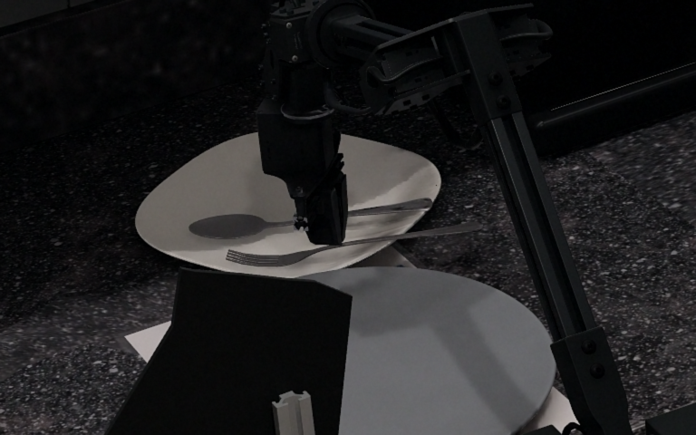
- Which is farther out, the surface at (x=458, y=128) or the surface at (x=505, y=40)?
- The surface at (x=458, y=128).
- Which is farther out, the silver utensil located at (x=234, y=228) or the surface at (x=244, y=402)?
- The silver utensil located at (x=234, y=228).
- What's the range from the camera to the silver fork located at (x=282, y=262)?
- 1.8 m.
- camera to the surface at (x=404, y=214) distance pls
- 1.8 m.
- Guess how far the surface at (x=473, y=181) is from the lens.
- 1.9 m.
